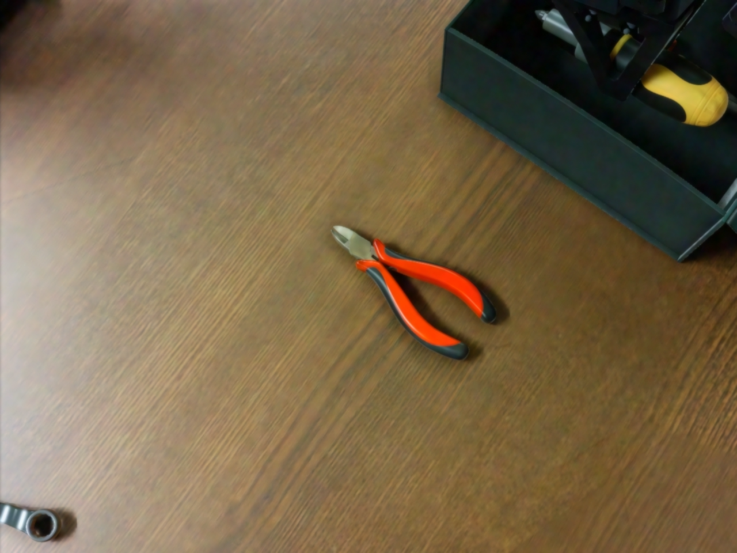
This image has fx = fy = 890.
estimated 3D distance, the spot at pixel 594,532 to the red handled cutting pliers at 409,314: 161 millimetres
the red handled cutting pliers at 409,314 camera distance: 523 millimetres
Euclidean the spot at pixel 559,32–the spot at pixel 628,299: 162 millimetres
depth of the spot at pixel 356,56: 581 millimetres
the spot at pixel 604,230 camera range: 547 millimetres
